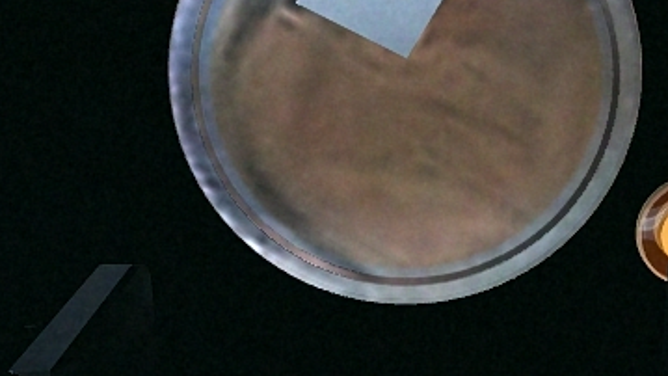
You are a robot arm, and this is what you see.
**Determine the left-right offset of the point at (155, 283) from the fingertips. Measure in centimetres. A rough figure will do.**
7 centimetres to the left to line up with the point at (155, 283).

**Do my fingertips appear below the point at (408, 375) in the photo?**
No.

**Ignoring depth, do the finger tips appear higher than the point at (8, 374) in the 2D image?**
Yes.

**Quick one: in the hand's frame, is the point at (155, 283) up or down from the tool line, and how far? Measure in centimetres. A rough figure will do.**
The TCP, moving up or down in the gripper's frame to center on the point at (155, 283), needs to go 3 centimetres down.

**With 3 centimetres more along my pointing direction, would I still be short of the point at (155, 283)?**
yes

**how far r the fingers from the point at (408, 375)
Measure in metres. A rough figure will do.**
Estimated at 0.09 metres.

